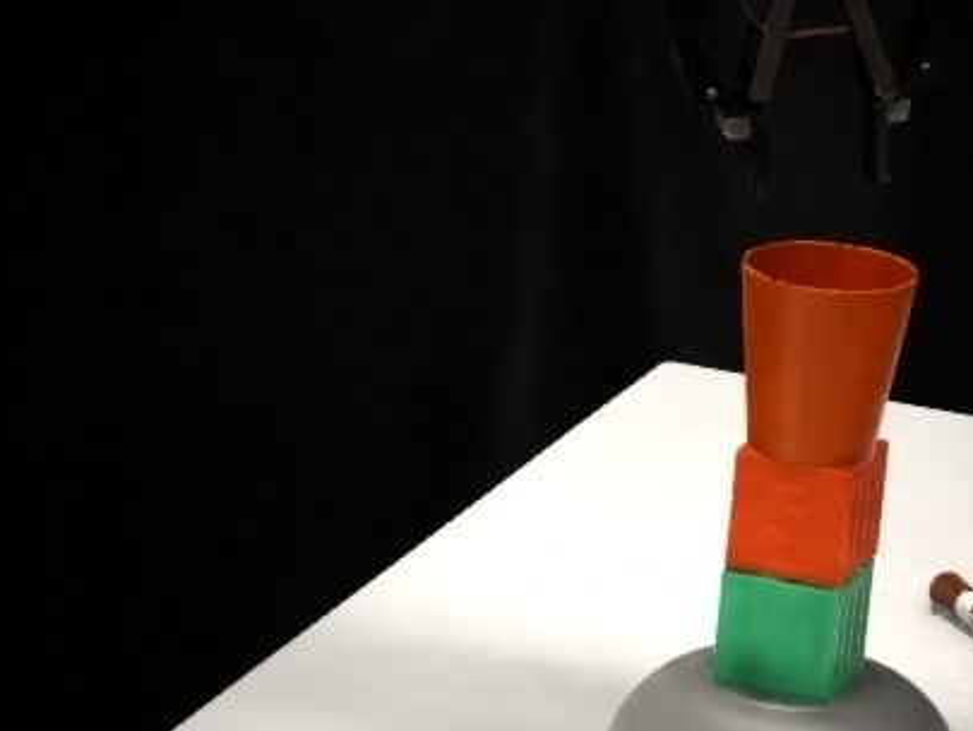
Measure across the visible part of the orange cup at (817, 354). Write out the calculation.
Actual span ~ 6.7 cm
Edge pixels: (745, 354), (898, 354)
Span in the image = 898 - 745 = 153 px
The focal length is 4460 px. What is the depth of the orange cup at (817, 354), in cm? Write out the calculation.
Distance from the camera = focal length * actual span / span in the image = 4460 * 6.7 / 153 = 195.3 cm
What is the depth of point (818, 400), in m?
1.929
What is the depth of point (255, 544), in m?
3.097
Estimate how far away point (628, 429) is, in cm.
256.2
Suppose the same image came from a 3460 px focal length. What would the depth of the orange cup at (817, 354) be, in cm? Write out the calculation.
Distance from the camera = focal length * actual span / span in the image = 3460 * 6.7 / 153 = 151.5 cm
